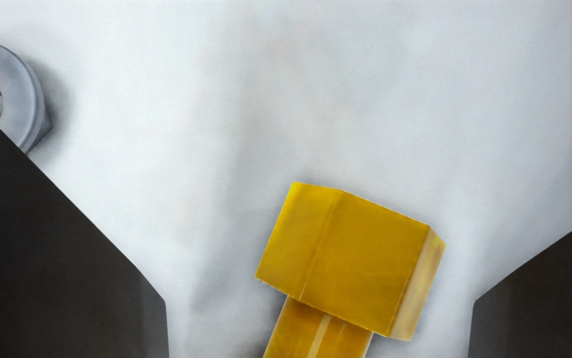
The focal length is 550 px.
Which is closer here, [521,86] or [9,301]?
[9,301]

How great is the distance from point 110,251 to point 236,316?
0.153 ft

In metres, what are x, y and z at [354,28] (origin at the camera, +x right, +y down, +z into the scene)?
(0.014, -0.030, 0.112)

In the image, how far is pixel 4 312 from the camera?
1.69 inches

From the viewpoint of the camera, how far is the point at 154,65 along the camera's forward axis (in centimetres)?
11.0

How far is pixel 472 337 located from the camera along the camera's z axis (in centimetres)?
9.2

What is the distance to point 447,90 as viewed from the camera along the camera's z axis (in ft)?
0.363

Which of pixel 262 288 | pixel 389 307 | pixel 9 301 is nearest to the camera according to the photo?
pixel 9 301

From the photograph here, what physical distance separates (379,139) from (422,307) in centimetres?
3.4

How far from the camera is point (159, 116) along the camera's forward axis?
10.9 cm

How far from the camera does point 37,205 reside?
0.048 m

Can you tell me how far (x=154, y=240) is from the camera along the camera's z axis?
10.7 cm

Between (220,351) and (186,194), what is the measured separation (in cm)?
3.1

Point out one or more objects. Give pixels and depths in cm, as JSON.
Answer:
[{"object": "yellow toy bolt", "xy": [367, 271], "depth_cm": 8.2}]

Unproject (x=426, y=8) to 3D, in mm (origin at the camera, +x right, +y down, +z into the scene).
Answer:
(28, -34, 112)

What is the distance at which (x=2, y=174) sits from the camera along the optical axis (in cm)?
4.2

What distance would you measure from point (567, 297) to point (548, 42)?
0.220 ft

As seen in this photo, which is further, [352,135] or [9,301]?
[352,135]
